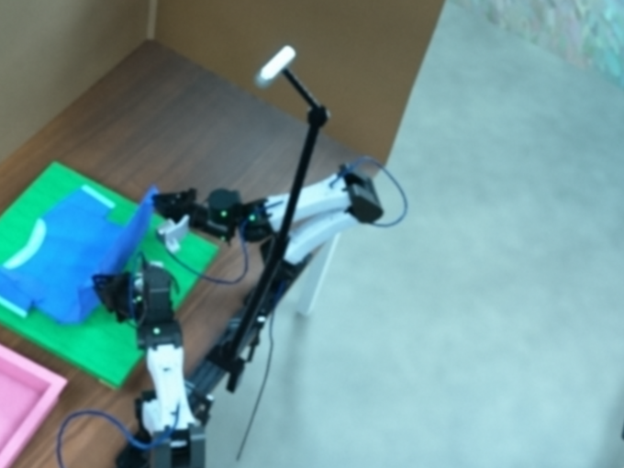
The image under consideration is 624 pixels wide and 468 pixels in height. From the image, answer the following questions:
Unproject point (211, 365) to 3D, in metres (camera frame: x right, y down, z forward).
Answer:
(-0.230, 0.301, 2.148)

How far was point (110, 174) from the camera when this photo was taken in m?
2.449

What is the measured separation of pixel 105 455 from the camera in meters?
1.982

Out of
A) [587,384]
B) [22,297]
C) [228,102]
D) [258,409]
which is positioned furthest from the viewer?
[587,384]

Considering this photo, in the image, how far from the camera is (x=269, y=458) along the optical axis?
2856 millimetres

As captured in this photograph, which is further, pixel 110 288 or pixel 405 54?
pixel 405 54

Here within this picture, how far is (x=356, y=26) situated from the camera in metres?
2.392

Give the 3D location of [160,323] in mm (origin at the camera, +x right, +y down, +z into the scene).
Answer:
(-294, 173, 1814)

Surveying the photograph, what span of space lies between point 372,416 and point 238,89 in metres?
1.117

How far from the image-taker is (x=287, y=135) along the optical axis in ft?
8.741

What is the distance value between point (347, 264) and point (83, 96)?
1.189 metres

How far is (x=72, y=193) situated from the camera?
7.506 ft

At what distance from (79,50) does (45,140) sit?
0.255 m

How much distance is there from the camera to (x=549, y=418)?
10.322 ft

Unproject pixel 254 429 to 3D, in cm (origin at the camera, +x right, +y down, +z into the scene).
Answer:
(-17.7, 60.5, 290.3)

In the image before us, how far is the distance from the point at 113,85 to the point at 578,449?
6.133 feet

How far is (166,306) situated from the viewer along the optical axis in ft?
5.887

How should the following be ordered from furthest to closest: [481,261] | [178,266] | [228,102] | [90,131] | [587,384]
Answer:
1. [481,261]
2. [587,384]
3. [228,102]
4. [90,131]
5. [178,266]

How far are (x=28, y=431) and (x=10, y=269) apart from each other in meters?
0.404

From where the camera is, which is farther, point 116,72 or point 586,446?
point 586,446

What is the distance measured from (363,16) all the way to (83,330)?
3.378 feet

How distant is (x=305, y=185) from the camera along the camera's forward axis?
2561 millimetres

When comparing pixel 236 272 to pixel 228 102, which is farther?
pixel 228 102
